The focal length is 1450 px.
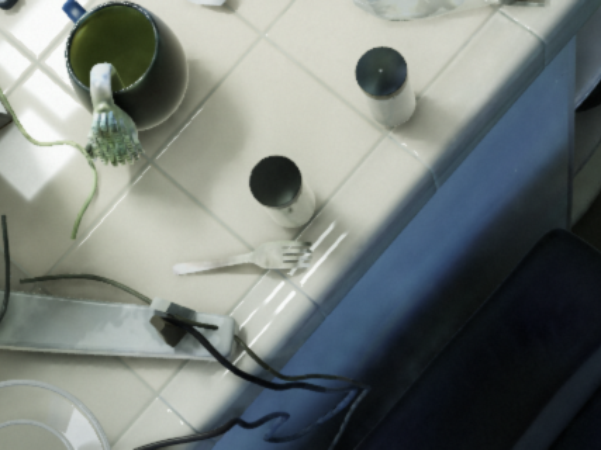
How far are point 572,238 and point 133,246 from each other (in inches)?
19.97

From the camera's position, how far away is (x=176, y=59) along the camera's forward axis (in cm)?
126.7

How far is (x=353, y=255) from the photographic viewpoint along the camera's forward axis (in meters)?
1.272

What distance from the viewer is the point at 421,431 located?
4.977ft

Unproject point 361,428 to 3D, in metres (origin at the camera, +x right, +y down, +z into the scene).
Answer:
(0.079, 0.266, 1.895)

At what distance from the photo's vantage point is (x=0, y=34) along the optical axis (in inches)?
54.70

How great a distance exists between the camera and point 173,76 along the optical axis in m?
1.266

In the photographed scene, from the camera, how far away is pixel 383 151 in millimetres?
1294

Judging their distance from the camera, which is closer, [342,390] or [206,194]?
[206,194]

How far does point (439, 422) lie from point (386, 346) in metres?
0.179

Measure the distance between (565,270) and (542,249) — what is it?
0.112ft

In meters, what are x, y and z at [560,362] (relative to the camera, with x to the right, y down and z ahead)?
(0.271, 0.143, 1.513)

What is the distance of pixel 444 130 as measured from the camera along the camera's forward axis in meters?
1.284

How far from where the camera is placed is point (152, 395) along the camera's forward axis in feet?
4.181

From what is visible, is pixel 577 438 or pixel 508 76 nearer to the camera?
pixel 508 76

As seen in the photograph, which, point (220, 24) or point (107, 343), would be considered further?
point (220, 24)

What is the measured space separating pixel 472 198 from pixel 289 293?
1.059 feet
